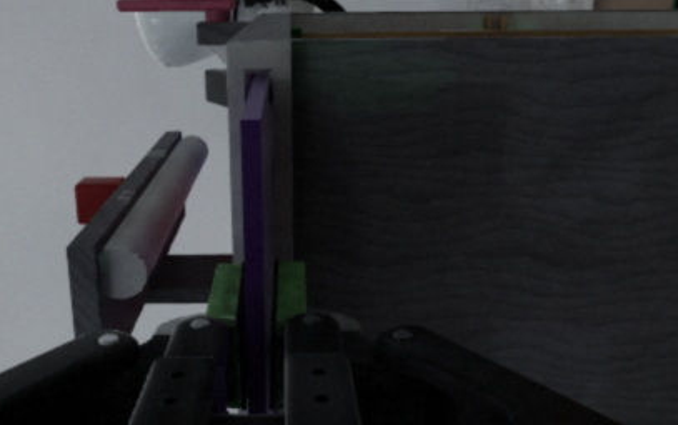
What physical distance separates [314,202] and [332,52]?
1.84 inches

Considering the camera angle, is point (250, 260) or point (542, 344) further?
point (542, 344)

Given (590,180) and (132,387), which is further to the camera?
(590,180)

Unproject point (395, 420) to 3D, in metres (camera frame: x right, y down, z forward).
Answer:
(0.011, 0.042, 0.157)

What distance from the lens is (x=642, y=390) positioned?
269 millimetres

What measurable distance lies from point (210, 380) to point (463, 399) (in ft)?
0.151

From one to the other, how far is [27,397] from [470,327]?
6.23 inches

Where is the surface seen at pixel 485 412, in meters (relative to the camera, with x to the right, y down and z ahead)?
(0.026, 0.035, 0.138)

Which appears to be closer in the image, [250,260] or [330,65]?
[250,260]

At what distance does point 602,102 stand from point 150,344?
155mm

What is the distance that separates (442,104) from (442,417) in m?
0.109

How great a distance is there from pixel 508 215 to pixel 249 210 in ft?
0.381

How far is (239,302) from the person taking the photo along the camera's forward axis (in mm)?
178

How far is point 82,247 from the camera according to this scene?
10.47 inches

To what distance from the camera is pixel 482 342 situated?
0.853 ft

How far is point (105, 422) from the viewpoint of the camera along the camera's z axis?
154mm

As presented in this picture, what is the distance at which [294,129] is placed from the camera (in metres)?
0.236

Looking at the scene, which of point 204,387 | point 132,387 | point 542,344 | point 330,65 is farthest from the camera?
point 542,344

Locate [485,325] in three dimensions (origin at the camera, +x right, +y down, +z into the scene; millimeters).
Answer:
(48, 38, 258)

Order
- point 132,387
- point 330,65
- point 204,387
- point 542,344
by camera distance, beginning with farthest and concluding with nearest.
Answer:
point 542,344
point 330,65
point 132,387
point 204,387

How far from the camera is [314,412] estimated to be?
4.78 inches

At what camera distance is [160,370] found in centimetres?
13.4

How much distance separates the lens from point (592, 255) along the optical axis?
254mm
